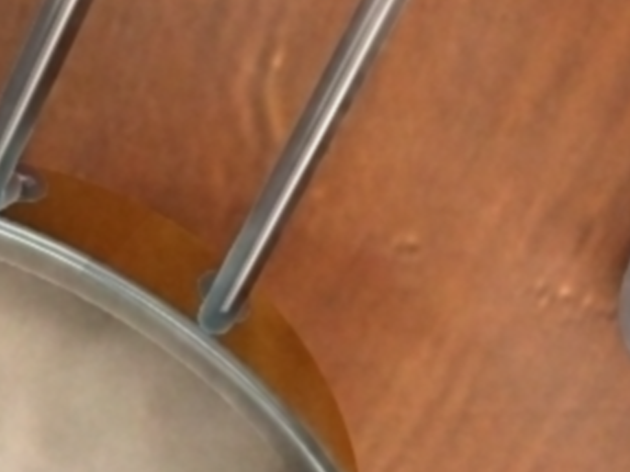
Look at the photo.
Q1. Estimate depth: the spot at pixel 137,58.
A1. 129 mm

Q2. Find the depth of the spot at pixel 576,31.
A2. 125 mm

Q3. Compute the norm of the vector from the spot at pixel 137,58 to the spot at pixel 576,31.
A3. 72 mm

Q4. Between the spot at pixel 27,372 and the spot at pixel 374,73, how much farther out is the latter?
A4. 35 mm

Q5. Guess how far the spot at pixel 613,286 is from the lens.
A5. 139 mm

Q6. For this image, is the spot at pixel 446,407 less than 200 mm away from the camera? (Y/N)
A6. Y

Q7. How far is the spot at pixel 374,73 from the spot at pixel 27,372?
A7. 71 mm

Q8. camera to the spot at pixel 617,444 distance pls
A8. 149 mm

